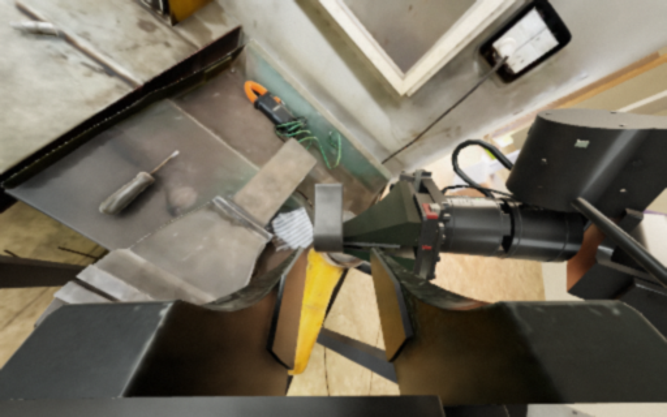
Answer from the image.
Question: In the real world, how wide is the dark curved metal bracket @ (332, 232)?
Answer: 2.1 cm

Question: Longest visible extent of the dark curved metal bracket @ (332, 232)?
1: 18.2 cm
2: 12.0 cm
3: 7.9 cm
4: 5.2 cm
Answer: 4

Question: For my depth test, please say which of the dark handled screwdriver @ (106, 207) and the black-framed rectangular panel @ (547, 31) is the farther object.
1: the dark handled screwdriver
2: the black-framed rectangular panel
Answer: 2

